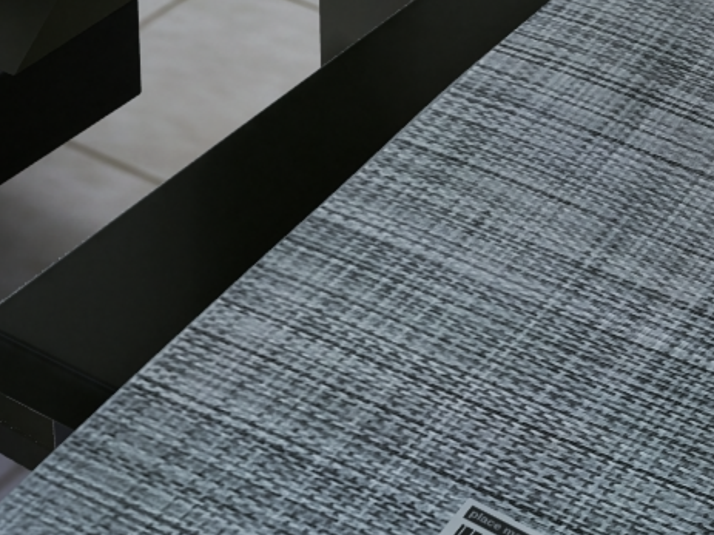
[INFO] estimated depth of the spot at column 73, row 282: 48 centimeters
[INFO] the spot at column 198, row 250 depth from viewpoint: 49 centimeters
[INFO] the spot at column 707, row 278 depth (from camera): 48 centimeters
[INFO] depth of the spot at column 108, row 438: 43 centimeters
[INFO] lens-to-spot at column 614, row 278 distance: 48 centimeters
